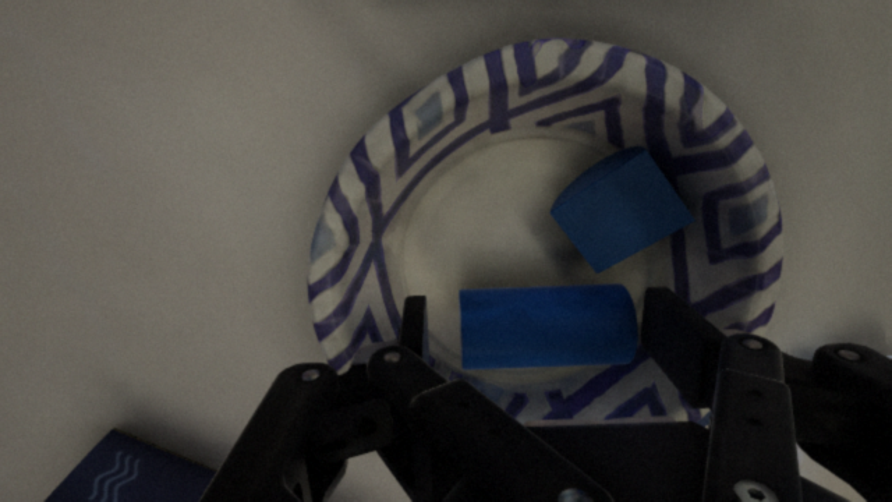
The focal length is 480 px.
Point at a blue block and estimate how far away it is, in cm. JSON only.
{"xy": [503, 338], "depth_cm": 16.1}
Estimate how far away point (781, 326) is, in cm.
19.6
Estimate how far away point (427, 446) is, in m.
0.091
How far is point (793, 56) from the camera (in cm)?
16.4
